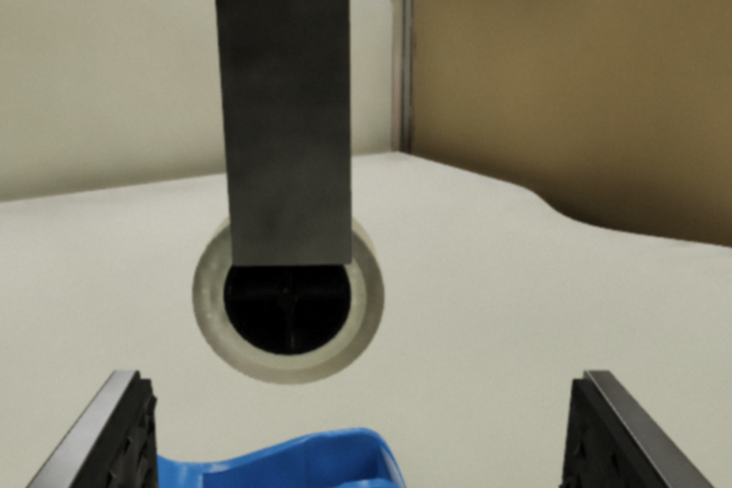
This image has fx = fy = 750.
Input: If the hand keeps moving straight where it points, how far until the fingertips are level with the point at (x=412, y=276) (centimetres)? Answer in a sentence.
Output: The fingertips would come level with the point at (x=412, y=276) after a forward move of 37 cm.
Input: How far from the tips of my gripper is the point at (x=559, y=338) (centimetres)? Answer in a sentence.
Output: The Euclidean distance from the gripper fingertips to the point at (x=559, y=338) is 31 cm.
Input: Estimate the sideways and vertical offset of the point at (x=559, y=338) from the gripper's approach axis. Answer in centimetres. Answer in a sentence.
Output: To line the gripper up with the point at (x=559, y=338) in its own frame, it should move 12 cm right and 10 cm down.
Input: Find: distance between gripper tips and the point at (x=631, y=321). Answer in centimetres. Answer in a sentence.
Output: The point at (x=631, y=321) sits 35 cm from the gripper's fingertips.
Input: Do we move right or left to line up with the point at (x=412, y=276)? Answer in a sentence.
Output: To bring the tool in line with the point at (x=412, y=276), nudge it right.
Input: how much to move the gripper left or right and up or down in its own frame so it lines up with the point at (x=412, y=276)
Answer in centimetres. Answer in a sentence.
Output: Aligning the claw with the point at (x=412, y=276) in the end effector's frame takes 5 cm right and 10 cm down.
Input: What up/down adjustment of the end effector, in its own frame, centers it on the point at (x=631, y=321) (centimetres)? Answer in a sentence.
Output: In the gripper's own frame, the vertical correction needed to align with the point at (x=631, y=321) is 10 cm down.
